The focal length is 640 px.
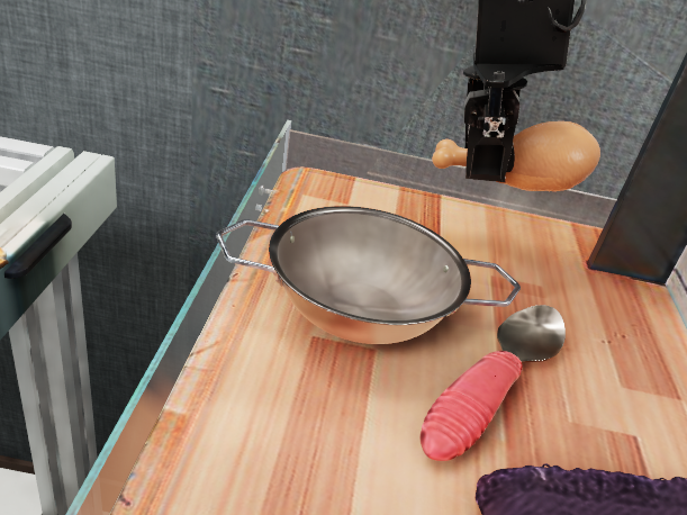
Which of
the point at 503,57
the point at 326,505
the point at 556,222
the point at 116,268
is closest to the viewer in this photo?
the point at 326,505

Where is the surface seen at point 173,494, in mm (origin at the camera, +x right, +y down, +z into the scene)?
(-60, 83, 225)

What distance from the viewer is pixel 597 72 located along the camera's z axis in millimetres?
454

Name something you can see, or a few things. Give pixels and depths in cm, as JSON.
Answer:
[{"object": "metal pan", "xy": [399, 288], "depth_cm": 34.3}, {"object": "chicken drumstick", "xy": [573, 161], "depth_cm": 35.1}, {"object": "spoon", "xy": [523, 331], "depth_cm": 33.0}]

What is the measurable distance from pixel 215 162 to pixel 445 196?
0.202 meters

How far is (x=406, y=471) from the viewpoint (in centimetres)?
24.8

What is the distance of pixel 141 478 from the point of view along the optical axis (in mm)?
228

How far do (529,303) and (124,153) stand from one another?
0.363 metres

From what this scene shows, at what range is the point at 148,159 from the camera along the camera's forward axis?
0.543m

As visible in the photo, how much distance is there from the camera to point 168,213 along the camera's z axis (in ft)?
1.868

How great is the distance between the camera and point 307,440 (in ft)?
0.832

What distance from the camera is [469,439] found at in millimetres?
253

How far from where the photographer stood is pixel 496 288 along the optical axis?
363 millimetres

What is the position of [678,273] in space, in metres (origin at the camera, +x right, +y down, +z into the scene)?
(0.201, 0.010, 0.382)

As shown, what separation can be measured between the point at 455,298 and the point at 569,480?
95mm

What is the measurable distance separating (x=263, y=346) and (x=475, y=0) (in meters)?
0.291

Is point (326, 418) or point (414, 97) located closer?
point (326, 418)

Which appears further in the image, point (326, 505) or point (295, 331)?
point (295, 331)
